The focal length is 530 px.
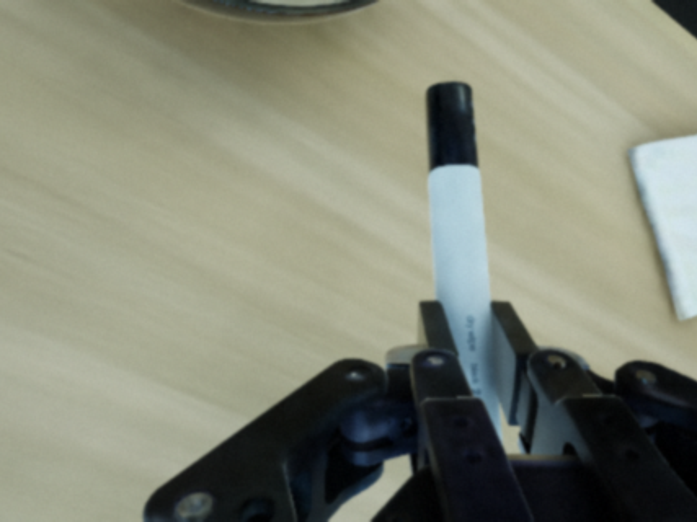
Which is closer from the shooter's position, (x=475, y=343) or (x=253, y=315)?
(x=475, y=343)

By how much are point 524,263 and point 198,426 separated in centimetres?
19.2

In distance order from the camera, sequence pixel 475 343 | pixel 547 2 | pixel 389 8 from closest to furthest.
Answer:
pixel 475 343, pixel 389 8, pixel 547 2

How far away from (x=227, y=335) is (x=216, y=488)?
15.3cm

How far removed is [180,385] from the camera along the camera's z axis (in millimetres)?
225

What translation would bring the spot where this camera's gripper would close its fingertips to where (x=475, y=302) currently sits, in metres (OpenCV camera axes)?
(0.002, -0.009, -0.010)

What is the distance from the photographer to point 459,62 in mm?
307

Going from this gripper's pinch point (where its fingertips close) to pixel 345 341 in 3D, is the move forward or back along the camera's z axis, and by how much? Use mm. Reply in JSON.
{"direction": "forward", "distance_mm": 82}

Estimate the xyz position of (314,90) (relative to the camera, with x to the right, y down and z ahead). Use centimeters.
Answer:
(-1.7, -8.7, 27.1)

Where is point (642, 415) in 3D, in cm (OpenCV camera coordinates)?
(6.5, 3.4, 11.5)

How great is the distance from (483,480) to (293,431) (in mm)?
37

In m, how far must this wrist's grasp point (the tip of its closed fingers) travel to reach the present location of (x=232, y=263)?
0.115

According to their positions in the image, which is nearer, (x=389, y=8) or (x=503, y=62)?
(x=389, y=8)

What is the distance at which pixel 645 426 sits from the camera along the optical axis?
0.116 meters

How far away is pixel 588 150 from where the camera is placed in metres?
0.331

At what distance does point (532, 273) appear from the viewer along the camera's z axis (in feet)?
0.980

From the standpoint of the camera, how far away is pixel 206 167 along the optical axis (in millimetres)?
245

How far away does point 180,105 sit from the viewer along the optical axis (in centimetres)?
24.6

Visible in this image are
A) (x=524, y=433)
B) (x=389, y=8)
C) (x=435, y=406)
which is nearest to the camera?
(x=435, y=406)

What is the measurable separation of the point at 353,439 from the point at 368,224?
16.0 centimetres

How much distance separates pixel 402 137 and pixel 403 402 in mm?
193

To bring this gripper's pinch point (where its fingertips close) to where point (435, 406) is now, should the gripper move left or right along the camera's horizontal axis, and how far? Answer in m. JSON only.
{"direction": "left", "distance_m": 0.020}

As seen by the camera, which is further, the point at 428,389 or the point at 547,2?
the point at 547,2

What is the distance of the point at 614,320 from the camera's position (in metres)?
0.314

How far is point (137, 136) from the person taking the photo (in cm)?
23.7

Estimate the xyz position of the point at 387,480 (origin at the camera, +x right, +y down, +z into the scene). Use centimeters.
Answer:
(1.9, 10.3, 24.8)

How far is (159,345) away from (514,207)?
20.3cm
